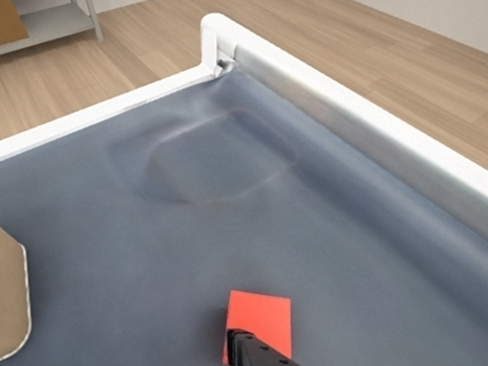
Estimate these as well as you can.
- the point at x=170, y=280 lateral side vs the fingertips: left
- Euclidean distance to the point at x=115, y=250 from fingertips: 100 millimeters
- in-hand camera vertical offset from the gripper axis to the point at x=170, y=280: up by 6 millimeters
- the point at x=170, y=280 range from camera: 180 millimeters
